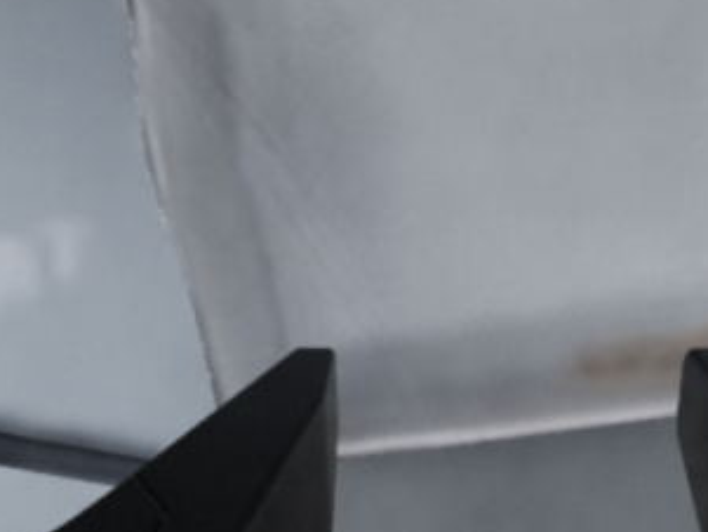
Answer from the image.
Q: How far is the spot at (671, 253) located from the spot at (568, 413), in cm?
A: 3.8 cm
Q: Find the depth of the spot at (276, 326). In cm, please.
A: 21.5 cm
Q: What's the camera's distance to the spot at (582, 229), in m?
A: 0.209 m
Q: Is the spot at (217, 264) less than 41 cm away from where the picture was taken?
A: Yes
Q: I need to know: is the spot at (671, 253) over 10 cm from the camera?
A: Yes
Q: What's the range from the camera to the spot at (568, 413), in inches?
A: 8.2 in
